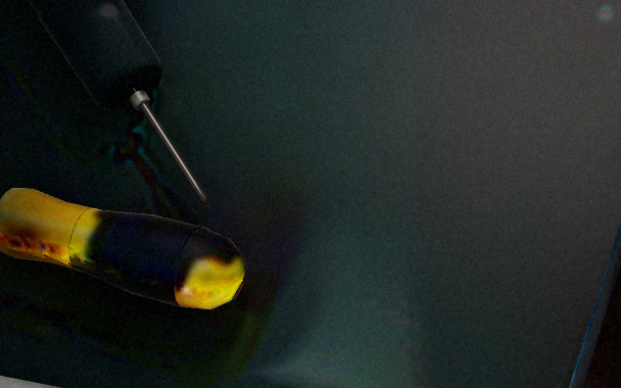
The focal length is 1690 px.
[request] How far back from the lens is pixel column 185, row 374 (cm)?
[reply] That's 61.7 cm.
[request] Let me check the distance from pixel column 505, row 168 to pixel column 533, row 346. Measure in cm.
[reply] About 6.7 cm, straight-line.
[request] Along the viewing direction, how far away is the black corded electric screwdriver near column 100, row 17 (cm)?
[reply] Roughly 63.5 cm from the viewpoint.
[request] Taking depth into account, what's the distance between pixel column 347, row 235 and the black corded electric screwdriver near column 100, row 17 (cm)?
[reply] approx 12.4 cm
